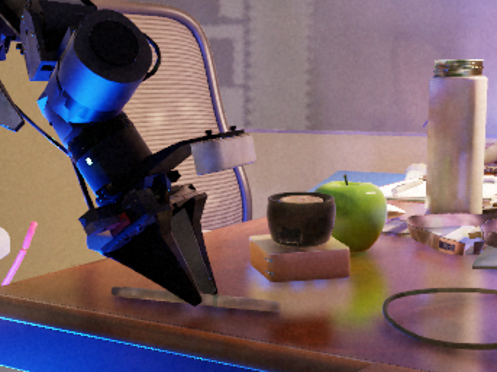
How wide is the black bottle cap at (294, 219), so I know how far to open the claw? Round it. 0.06 metres.
How far away from the viewer does the black bottle cap at (294, 219) sit? Round it. 0.76 metres.
How far would I have to move to get from the black bottle cap at (294, 219) to the thermos bottle at (447, 190) in a straight line? Round it. 0.31 metres.
